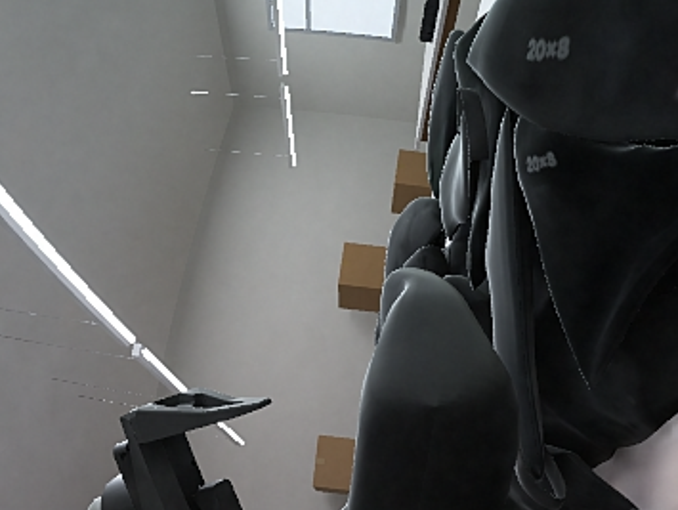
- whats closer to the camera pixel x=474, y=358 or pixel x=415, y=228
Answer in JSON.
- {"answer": "pixel x=474, y=358"}
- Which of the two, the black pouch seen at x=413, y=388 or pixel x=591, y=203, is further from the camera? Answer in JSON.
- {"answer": "pixel x=591, y=203"}
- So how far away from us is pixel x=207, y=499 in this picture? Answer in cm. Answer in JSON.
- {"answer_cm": 35.1}
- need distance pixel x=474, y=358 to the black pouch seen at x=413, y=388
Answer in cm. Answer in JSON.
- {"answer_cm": 1.8}
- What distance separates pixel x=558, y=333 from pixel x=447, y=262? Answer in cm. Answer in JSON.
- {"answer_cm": 24.0}
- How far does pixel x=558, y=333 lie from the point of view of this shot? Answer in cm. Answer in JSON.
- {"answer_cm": 35.3}
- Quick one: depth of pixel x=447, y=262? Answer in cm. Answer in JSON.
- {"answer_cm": 58.7}
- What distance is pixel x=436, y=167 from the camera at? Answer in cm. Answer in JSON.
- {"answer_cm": 66.2}
